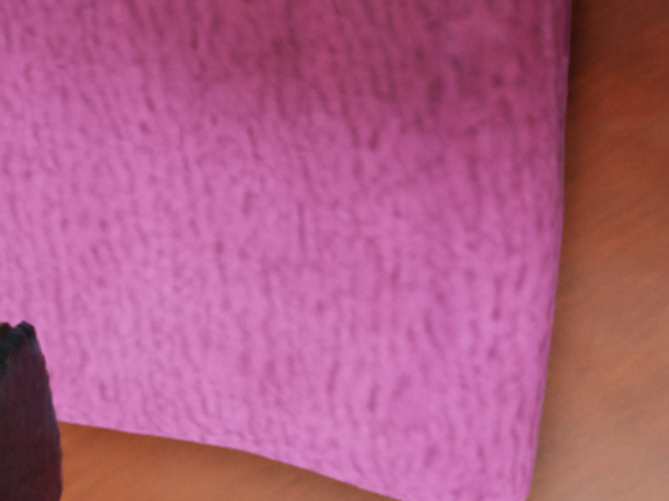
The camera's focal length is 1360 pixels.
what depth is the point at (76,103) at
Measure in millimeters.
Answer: around 200 mm
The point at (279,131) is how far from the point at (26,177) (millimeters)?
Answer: around 42 mm
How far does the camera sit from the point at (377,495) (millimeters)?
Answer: around 204 mm
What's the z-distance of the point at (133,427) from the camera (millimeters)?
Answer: around 205 mm
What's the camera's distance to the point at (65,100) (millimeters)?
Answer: around 200 mm
